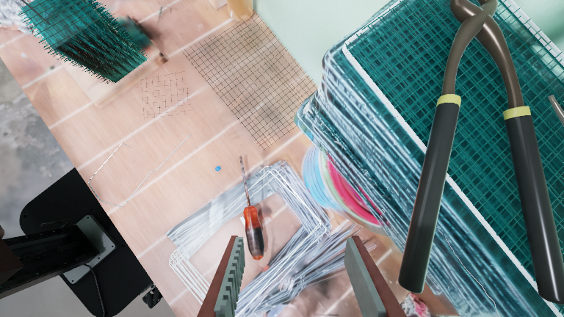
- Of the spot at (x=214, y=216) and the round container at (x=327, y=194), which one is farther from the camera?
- I think the spot at (x=214, y=216).
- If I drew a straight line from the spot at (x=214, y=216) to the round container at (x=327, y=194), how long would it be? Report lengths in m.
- 0.267 meters or so.
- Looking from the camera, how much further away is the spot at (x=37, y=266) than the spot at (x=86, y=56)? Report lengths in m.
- It's 0.249 meters deeper.
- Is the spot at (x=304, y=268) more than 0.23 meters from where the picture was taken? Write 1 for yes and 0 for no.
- 1
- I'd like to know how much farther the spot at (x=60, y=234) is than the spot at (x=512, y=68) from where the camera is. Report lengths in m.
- The spot at (x=60, y=234) is farther by 0.554 meters.
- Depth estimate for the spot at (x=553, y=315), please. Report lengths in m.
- Estimated at 0.148 meters.
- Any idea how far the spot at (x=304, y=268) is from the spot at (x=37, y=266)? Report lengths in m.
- Estimated: 0.784 meters.
